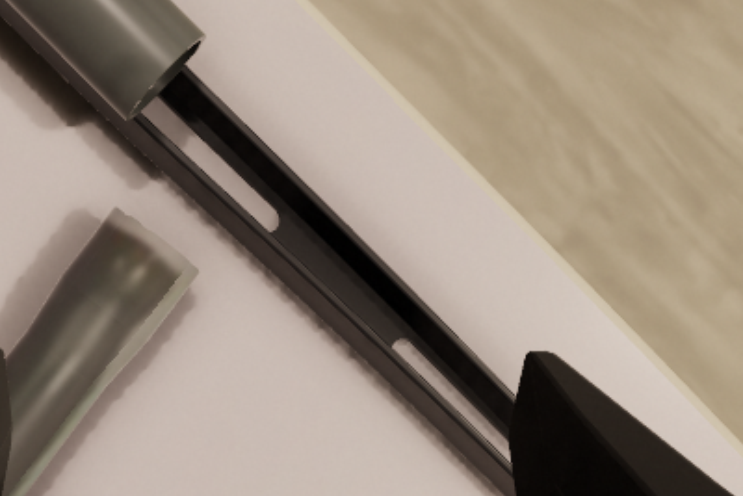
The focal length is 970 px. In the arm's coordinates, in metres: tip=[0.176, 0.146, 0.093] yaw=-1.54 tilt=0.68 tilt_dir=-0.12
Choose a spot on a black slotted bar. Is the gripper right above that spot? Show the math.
Black slotted bar: pixel (389, 309)
Going straight down, the gripper lands at: (184, 330)
Gap right in the picture ≈ 0.050 m
Gap up in the picture ≈ 0.006 m
Picture right, in the arm's axes = (cos(yaw), sin(yaw)) = (cos(-1.54), sin(-1.54)) = (0.031, -1.000)
Picture up, in the arm's axes = (-sin(yaw), cos(yaw)) = (1.000, 0.031)
Move = gap right × picture right + gap up × picture up = 0.050 × (0.031, -1.000) + 0.006 × (1.000, 0.031) = (0.008, -0.050) m
Target = tip + move = (0.176, 0.146) + (0.008, -0.050) = (0.184, 0.096) m
Length of the move = √(0.008² + (-0.050)²) = 0.051 m
Lined up (within 0.02 m)? 0.051 ≥ 0.02, so no
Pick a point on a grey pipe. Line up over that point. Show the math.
Grey pipe: pixel (121, 54)
Going straight down, the gripper lands at: (184, 330)
Gap right in the picture ≈ -0.019 m
Gap up in the picture ≈ 0.060 m
Picture right, in the arm's axes = (cos(yaw), sin(yaw)) = (cos(-1.54), sin(-1.54)) = (0.031, -1.000)
Picture up, in the arm's axes = (-sin(yaw), cos(yaw)) = (1.000, 0.031)
Move = gap right × picture right + gap up × picture up = -0.019 × (0.031, -1.000) + 0.060 × (1.000, 0.031) = (0.059, 0.021) m
Target = tip + move = (0.176, 0.146) + (0.059, 0.021) = (0.235, 0.167) m
Length of the move = √(0.059² + 0.021²) = 0.063 m
Lined up already (within 0.02 m)? 0.063 ≥ 0.02, so no
